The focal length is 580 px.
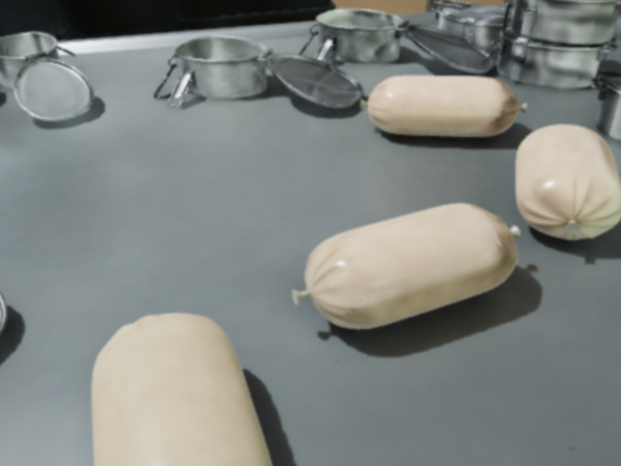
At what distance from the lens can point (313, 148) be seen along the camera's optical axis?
0.772 meters

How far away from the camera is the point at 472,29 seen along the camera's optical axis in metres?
1.008

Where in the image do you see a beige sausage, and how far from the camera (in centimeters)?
(351, 265), 45.4 centimeters

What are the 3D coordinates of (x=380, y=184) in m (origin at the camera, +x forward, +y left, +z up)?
(0.690, -0.083, 0.057)

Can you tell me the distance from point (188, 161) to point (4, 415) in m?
0.404

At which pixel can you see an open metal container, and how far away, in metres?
(372, 29), 0.993 metres

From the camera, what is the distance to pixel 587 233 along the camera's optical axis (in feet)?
1.832

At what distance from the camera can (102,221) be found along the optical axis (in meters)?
0.640

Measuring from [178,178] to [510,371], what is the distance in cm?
44.9

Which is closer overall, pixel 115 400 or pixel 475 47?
pixel 115 400

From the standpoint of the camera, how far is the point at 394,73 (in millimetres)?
990

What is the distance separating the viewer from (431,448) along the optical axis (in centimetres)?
40.0

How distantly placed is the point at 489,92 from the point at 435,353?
40.0 cm

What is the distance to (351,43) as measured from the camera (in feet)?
3.340

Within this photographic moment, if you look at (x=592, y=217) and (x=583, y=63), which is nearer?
(x=592, y=217)

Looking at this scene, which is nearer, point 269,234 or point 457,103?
point 269,234

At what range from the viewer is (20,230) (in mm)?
629

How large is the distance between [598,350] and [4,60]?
0.954 m

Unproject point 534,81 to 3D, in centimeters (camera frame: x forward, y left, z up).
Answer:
(92.1, -35.0, 23.7)
